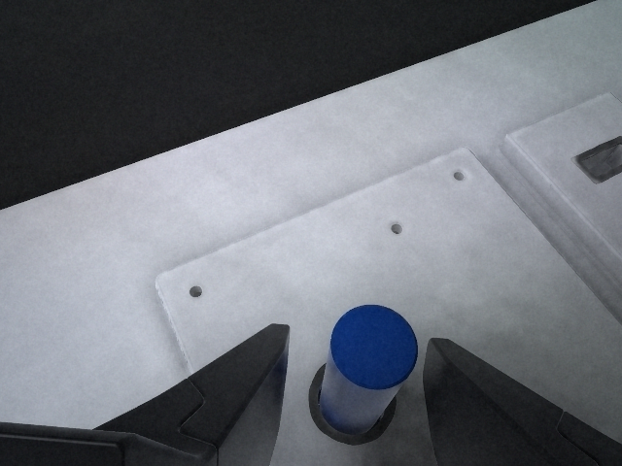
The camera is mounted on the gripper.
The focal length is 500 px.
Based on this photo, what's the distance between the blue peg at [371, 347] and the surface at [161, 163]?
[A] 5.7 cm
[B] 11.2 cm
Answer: [B] 11.2 cm
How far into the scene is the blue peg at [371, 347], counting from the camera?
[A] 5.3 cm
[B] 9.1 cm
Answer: [B] 9.1 cm
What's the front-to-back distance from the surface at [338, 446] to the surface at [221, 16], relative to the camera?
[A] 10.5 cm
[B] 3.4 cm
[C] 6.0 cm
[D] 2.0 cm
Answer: [A] 10.5 cm
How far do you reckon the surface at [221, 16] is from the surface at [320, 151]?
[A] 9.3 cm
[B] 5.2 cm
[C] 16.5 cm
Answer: [A] 9.3 cm
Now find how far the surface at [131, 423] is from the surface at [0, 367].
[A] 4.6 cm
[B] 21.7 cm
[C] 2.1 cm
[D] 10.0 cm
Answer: [D] 10.0 cm
